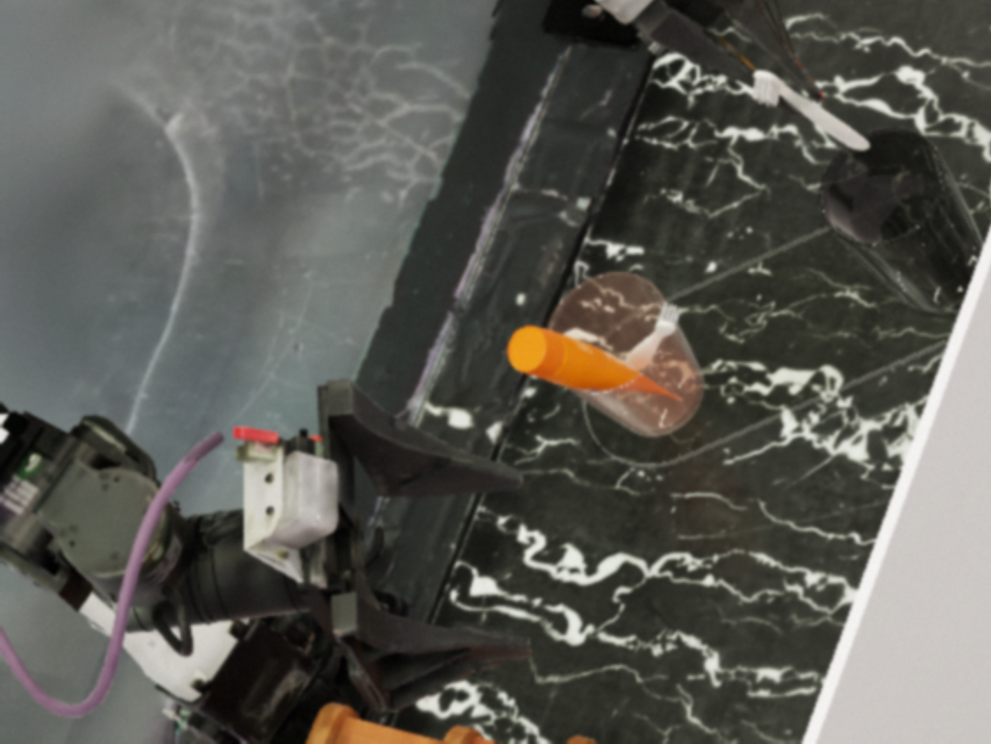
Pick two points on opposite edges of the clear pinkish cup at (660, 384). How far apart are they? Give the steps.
Actual size ≈ 6.8 cm
Edge pixels: (607, 416), (698, 363)
Size in pixels = √((698 − 607)² + (416 − 363)²) = 105 px
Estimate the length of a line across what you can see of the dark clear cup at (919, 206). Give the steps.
Actual size ≈ 7.8 cm
Edge pixels: (863, 263), (952, 174)
Size in pixels = √((952 − 863)² + (263 − 174)²) = 126 px
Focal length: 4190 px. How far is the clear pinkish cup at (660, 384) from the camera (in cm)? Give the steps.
Depth = focal length × actual size ÷ size in pixels = 4190 × 6.8 ÷ 105 = 271.4 cm
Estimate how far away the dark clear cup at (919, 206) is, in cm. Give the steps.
Depth = focal length × actual size ÷ size in pixels = 4190 × 7.8 ÷ 126 = 259.4 cm
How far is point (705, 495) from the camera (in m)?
2.628
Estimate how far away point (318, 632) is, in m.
2.676
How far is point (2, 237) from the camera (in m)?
2.945
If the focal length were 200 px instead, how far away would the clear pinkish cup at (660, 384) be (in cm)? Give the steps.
Depth = focal length × actual size ÷ size in pixels = 200 × 6.8 ÷ 105 = 13.0 cm
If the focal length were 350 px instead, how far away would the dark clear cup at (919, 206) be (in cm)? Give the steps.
Depth = focal length × actual size ÷ size in pixels = 350 × 7.8 ÷ 126 = 21.7 cm
